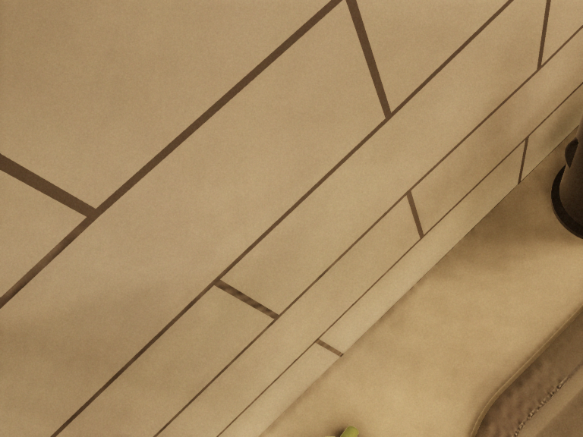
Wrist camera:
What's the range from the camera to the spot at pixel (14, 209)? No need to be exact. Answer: about 6 cm
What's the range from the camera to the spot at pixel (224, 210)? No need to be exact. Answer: about 9 cm
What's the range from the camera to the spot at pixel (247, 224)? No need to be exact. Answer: about 10 cm
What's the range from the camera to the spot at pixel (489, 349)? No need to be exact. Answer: about 18 cm
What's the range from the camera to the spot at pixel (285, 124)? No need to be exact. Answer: about 9 cm
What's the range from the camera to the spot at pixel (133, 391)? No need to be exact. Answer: about 11 cm
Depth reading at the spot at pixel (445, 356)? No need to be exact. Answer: about 19 cm
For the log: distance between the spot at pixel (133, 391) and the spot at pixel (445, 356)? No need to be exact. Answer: about 12 cm
